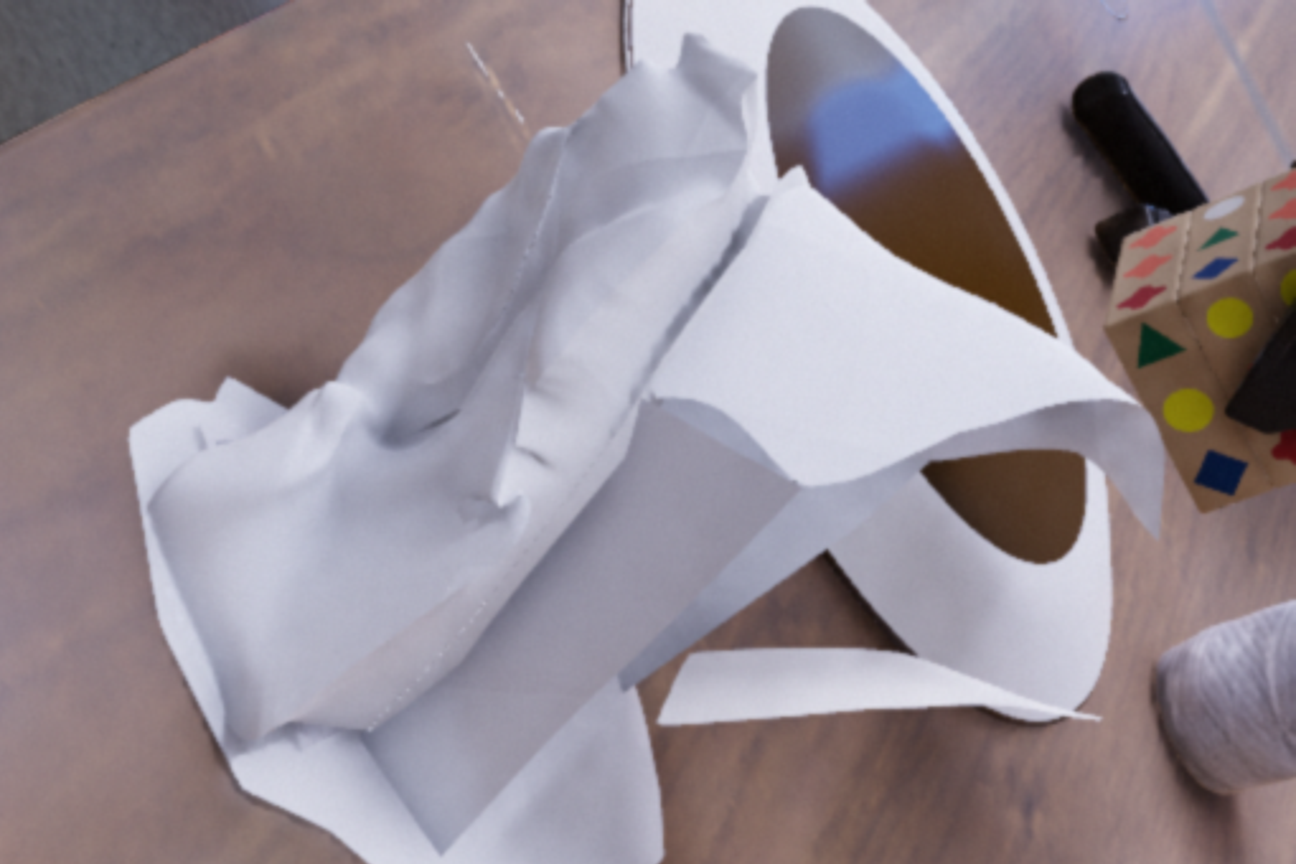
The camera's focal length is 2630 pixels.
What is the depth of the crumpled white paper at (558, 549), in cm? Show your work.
Physical size ≈ 15.6 cm
Endpoints: (249, 792), (918, 269)
Size in pixels = √((918 − 249)² + (792 − 269)²) = 849 px
Depth = focal length × physical size ÷ size in pixels = 2630 × 15.6 ÷ 849 = 48.3 cm
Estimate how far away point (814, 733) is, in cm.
62.9
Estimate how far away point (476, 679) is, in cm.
47.4
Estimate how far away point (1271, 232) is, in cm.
63.3
